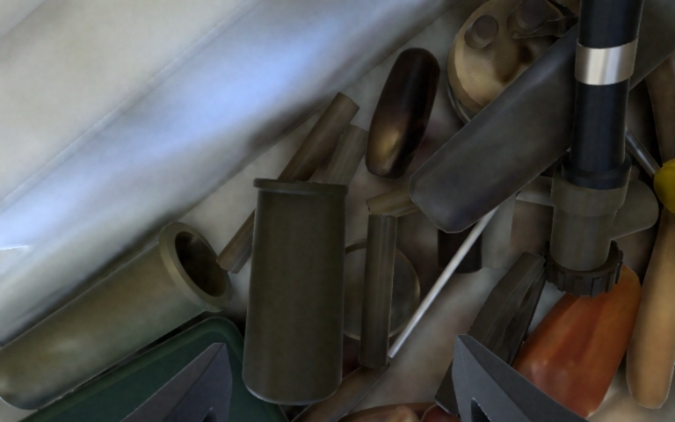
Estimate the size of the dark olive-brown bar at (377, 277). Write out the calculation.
Actual size ~ 7.7 cm
Edge pixels: (372, 368), (382, 215)
Size in the image = sqrt((382 - 372)**2 + (368 - 215)**2) = 153 px
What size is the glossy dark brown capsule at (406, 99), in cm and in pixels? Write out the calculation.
Actual size ~ 6.8 cm
Edge pixels: (381, 177), (424, 48)
Size in the image = sqrt((424 - 381)**2 + (177 - 48)**2) = 136 px
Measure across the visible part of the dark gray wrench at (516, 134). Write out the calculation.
Actual size ~ 4.0 cm
Edge pixels: (488, 104), (547, 167)
Size in the image = sqrt((547 - 488)**2 + (167 - 104)**2) = 86 px
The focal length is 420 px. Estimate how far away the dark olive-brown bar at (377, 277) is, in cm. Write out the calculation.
Depth = focal length * actual size / size in the image = 420 * 7.7 / 153 = 21.1 cm
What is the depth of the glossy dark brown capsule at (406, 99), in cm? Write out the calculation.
Depth = focal length * actual size / size in the image = 420 * 6.8 / 136 = 21.0 cm
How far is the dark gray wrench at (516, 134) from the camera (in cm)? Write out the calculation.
Depth = focal length * actual size / size in the image = 420 * 4.0 / 86 = 19.5 cm
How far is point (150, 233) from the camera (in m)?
0.23
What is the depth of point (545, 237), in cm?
23.8
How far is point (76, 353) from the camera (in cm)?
20.8
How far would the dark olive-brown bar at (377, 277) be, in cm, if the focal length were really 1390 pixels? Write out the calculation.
Depth = focal length * actual size / size in the image = 1390 * 7.7 / 153 = 70.0 cm
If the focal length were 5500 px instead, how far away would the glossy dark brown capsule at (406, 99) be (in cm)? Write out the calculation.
Depth = focal length * actual size / size in the image = 5500 * 6.8 / 136 = 275.0 cm
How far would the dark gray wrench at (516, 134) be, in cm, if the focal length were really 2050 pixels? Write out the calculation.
Depth = focal length * actual size / size in the image = 2050 * 4.0 / 86 = 95.3 cm
